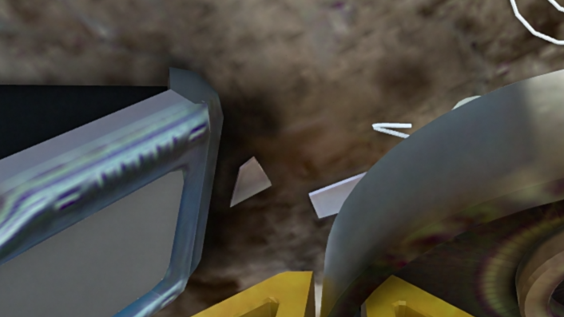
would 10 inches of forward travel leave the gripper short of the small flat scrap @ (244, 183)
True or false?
false

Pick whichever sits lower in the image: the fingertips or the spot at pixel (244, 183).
the fingertips

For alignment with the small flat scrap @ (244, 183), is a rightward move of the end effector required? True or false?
false

